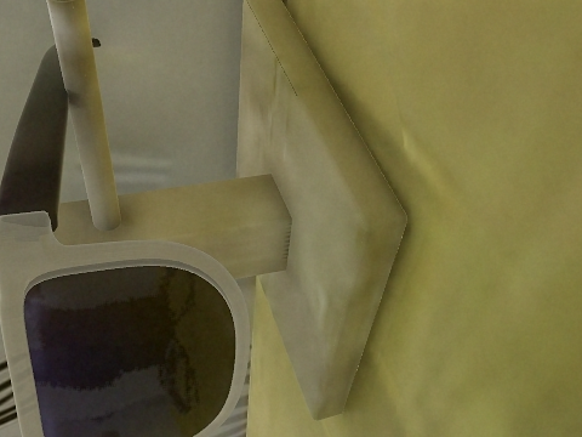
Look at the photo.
quick check: the surface at (569,100) or the wooden display rack @ (312,249) closer to cam? the surface at (569,100)
How far off is the surface at (530,21) from whoever took this picture? Roughly is fine. roughly 10 centimeters
Depth ordering question: the surface at (304,47) in front of the surface at (434,9) relative to the camera? no
Would you say the surface at (395,262) sits under 8 centimeters away from the camera? no
Ranking the surface at (341,356) and the surface at (502,391) by distance from the camera, which comes out farther? the surface at (341,356)
Estimate, in the real 3D scene, the distance from the surface at (530,21) to the wooden display rack @ (312,249). Roughly is fine. roughly 10 centimeters
Compute the norm of the vector from the surface at (341,356) to the surface at (304,47). Roughly is fine. roughly 9 centimeters
